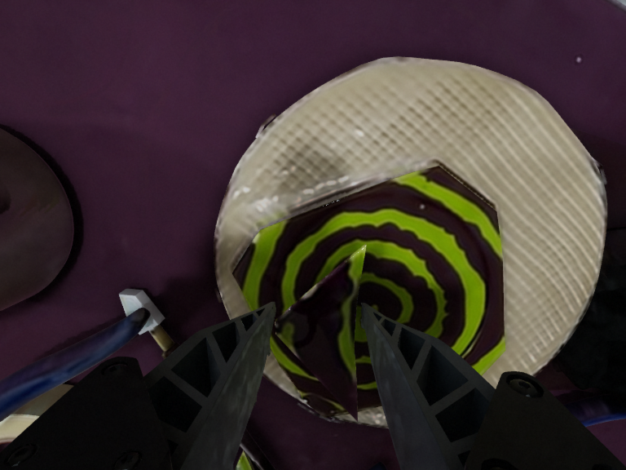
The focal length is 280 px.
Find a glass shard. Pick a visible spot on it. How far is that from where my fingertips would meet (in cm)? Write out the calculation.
Where the fingertips would meet: at (318, 320), depth: about 12.2 cm
Glass shard: at (329, 336), depth: about 11.9 cm
Forward = object depth - fingertip depth = 11.9 - 12.2 = -0.3 cm
Right of the fingertips: about 0.5 cm
Down from the fingertips: about 0.6 cm
Straight-line distance = sqrt(forward^2 + right^2 + down^2) = sqrt((-0.3)^2 + 0.5^2 + 0.6^2) = 0.8 cm
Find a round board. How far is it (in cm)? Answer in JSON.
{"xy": [506, 151], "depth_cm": 13.2}
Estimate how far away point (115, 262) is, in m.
0.15
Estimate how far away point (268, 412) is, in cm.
17.6
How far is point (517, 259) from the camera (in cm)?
14.4
